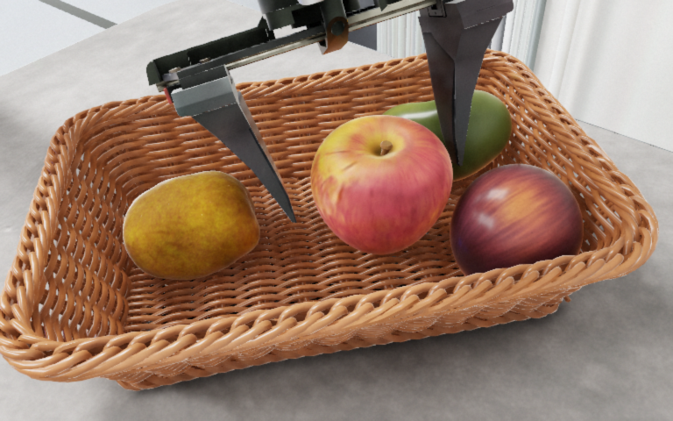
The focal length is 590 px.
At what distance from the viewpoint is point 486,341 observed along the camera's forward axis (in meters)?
0.298

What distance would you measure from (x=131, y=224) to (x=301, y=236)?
0.094 m

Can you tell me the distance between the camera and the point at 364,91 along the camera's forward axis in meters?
0.380

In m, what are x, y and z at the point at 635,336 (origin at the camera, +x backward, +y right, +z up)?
(-0.295, 0.150, -0.063)

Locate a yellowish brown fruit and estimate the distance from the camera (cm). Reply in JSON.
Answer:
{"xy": [203, 212], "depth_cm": 29.7}

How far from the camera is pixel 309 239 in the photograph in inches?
13.56

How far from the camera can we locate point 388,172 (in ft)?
0.905

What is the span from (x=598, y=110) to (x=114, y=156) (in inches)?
35.89

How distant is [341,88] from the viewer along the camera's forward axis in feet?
1.258

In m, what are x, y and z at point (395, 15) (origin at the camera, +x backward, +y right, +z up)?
(-0.281, 0.028, 0.093)

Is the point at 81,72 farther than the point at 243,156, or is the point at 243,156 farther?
the point at 81,72

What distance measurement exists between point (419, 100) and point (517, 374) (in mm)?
188

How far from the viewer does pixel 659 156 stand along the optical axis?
39.7 centimetres

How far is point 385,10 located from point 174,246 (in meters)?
0.156

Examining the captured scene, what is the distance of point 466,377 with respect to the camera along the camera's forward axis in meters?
0.284

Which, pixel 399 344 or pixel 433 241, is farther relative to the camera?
pixel 433 241

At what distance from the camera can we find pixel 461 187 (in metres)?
0.374
